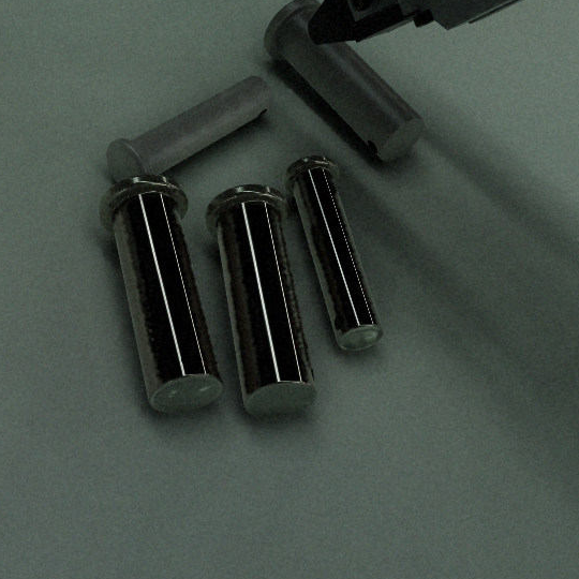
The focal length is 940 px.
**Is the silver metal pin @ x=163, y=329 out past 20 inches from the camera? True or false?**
False

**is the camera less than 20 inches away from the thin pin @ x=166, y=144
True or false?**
True

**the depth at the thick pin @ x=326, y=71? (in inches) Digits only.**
12.8

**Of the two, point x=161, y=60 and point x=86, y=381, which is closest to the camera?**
point x=86, y=381

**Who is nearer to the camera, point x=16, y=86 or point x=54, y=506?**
point x=54, y=506

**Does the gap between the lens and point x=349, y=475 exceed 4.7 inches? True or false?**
True

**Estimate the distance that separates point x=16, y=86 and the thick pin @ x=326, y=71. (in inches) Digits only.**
4.2

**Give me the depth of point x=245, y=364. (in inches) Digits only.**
9.7

